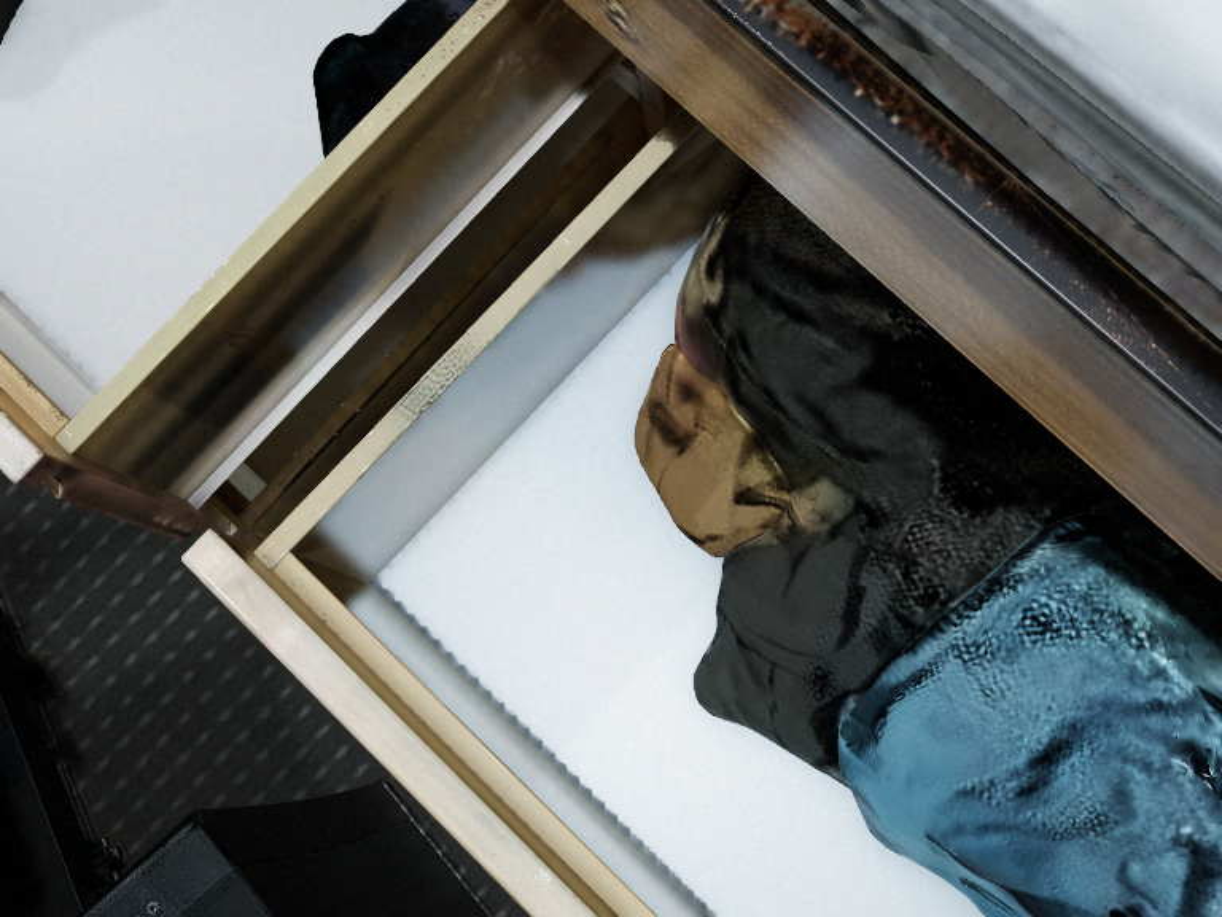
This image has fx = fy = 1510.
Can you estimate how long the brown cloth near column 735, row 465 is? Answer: roughly 100 mm
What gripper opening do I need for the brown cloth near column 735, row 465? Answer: roughly 59 mm
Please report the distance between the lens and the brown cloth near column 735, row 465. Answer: roughly 787 mm
